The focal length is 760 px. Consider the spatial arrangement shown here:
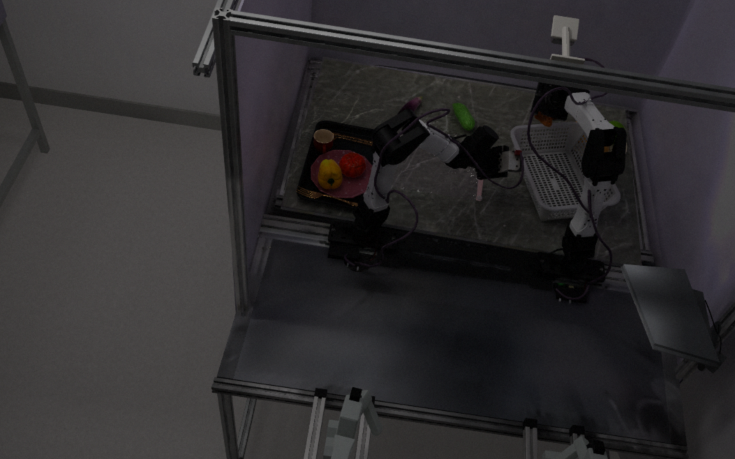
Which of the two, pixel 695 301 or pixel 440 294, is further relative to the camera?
pixel 440 294

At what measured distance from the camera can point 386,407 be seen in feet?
6.30

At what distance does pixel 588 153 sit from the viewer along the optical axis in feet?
6.31

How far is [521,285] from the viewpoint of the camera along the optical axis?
7.117 feet

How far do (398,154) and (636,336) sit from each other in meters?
0.86

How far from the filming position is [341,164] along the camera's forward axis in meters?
2.32

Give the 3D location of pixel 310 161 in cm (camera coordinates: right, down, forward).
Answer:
(-17.8, -21.4, 237.8)

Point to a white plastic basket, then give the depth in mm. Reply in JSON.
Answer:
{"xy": [515, 138], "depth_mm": 2382}

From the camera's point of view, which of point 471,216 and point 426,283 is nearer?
point 426,283

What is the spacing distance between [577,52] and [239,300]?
4.757 feet

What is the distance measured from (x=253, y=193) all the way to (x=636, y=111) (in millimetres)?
1522

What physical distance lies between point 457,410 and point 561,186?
2.871 feet

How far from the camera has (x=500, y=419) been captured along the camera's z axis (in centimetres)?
191.9

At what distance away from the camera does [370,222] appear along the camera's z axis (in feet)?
6.86

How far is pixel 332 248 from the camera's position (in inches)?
85.29

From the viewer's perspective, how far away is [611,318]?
83.82 inches

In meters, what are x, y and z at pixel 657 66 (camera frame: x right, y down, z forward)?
(1.002, -0.563, 2.578)

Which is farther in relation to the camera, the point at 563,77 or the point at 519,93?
the point at 519,93
